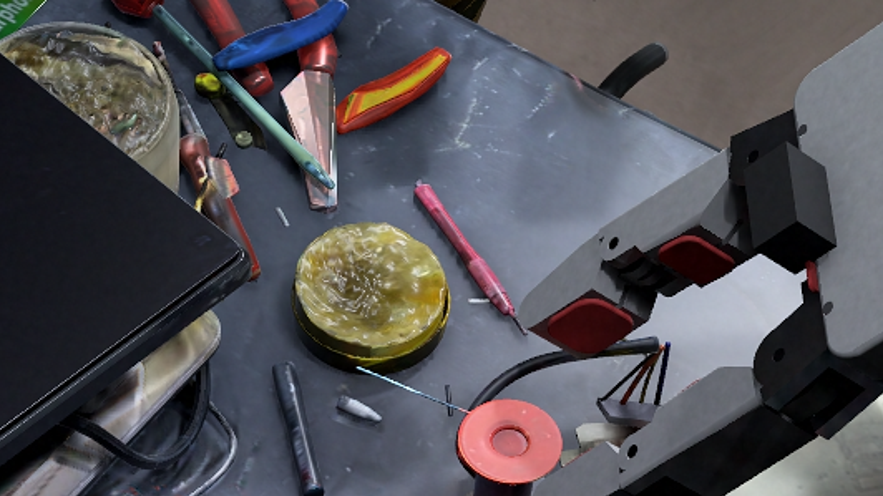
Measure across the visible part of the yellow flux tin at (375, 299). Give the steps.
Physical span: about 7.5 cm
Opposite edges: (290, 299), (449, 299)
Span in pixels = 449 - 290 = 159 px
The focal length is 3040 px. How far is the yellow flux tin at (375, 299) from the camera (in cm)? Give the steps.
Distance from the camera = focal length * physical span / span in pixels = 3040 * 7.5 / 159 = 143.4 cm
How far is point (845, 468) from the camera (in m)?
1.347
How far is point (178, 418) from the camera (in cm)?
136.9
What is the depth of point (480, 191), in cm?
146.2
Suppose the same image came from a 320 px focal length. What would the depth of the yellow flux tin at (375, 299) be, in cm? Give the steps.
Distance from the camera = focal length * physical span / span in pixels = 320 * 7.5 / 159 = 15.1 cm
